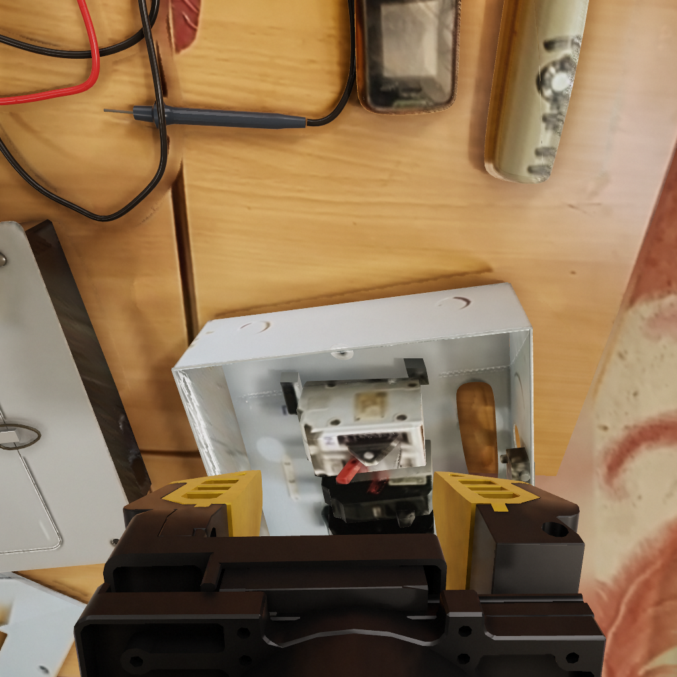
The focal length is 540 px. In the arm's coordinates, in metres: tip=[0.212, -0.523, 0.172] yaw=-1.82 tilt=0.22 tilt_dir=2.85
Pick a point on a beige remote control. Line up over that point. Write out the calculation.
Beige remote control: pixel (517, 90)
Where the gripper would land: (345, 286)
Error right in the picture ≈ 0.093 m
Error up in the picture ≈ 0.125 m
Picture right, in the arm's axes = (cos(yaw), sin(yaw)) = (cos(-1.82), sin(-1.82)) = (-0.247, -0.969)
Picture up, in the arm's axes = (-sin(yaw), cos(yaw)) = (0.969, -0.247)
Move = error right × picture right + error up × picture up = 0.093 × (-0.247, -0.969) + 0.125 × (0.969, -0.247) = (0.098, -0.121) m
Goal = tip + move = (0.212, -0.523) + (0.098, -0.121) = (0.310, -0.644) m
Length of the move = √(0.098² + (-0.121)²) = 0.156 m
Lined up before the move (within 0.02 m)? 0.156 ≥ 0.02, so no
